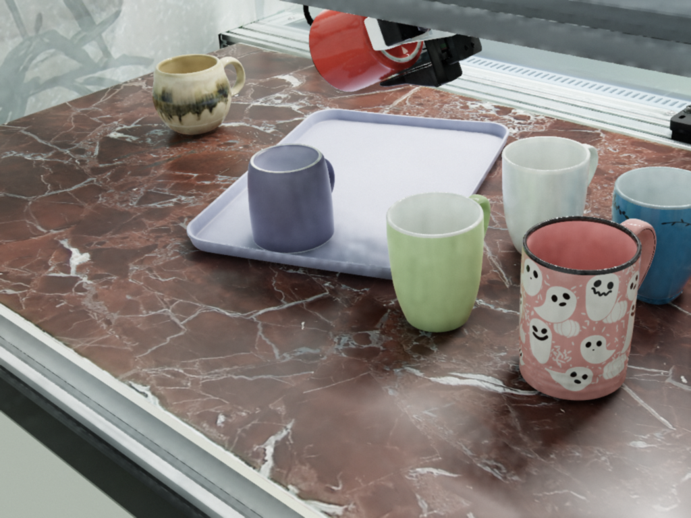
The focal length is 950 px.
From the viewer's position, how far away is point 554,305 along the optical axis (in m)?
0.70

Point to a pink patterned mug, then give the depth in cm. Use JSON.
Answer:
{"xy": [590, 332], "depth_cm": 70.0}

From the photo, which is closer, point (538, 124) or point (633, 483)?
point (633, 483)

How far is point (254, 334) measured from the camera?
844 mm

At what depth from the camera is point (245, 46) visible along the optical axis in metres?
1.60

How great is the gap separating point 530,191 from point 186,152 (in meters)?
0.51

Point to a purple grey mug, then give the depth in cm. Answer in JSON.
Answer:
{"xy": [295, 210], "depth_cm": 93.9}

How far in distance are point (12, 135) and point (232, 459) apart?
78.0 centimetres

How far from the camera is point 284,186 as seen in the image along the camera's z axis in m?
0.93

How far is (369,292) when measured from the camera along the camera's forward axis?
89.4 cm

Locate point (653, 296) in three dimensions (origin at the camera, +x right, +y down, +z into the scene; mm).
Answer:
(272, 33, 838)

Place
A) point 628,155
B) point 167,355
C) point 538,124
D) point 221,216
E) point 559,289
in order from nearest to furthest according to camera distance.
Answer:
point 559,289, point 167,355, point 221,216, point 628,155, point 538,124

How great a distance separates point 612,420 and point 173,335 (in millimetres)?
383

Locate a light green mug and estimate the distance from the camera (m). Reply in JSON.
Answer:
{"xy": [434, 228], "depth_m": 0.851}

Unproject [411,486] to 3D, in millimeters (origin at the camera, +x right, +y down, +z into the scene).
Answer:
(47, 160, 667)

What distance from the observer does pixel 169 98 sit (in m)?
1.22

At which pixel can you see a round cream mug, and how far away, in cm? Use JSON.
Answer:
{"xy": [181, 82], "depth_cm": 120.8}

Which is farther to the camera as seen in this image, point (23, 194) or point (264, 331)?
point (23, 194)

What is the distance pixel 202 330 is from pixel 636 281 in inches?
14.91

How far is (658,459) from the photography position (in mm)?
675

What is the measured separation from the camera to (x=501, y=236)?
97.2cm
